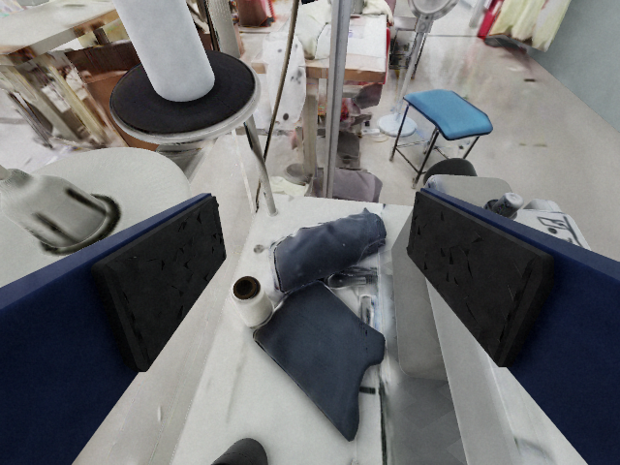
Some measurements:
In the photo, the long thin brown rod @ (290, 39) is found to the left of the gripper.
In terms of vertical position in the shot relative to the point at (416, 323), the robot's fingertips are further up.
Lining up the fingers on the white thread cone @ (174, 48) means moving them 0.094 m to the left and 0.086 m up.
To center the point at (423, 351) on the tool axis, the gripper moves 0.124 m to the right and 0.191 m down.
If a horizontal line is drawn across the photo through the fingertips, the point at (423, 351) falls below it.
